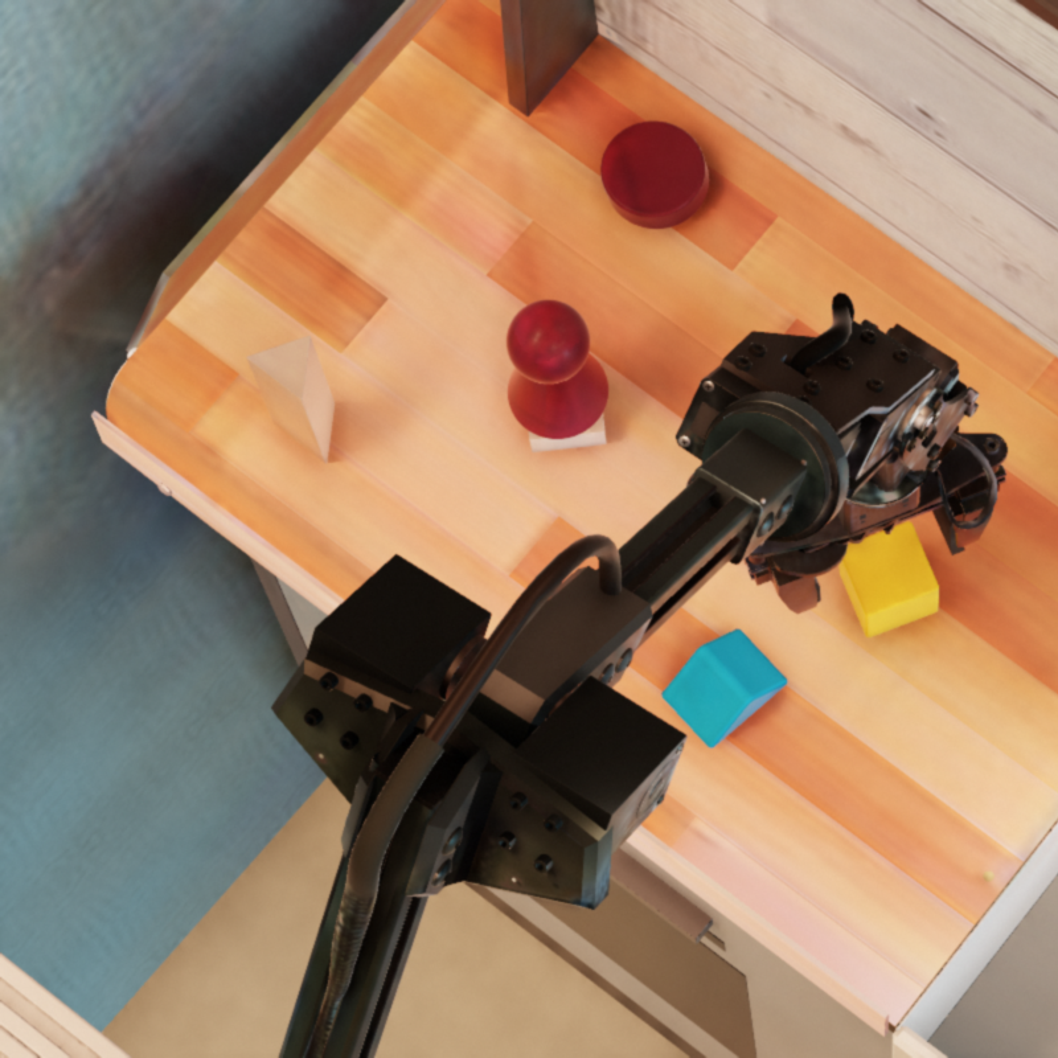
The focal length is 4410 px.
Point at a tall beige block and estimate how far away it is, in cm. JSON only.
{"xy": [308, 417], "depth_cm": 164.1}
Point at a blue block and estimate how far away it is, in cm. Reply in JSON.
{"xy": [728, 697], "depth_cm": 164.5}
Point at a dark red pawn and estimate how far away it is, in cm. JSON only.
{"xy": [554, 406], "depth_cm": 166.0}
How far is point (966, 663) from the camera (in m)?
1.665
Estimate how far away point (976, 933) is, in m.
1.639
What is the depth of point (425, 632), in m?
1.260
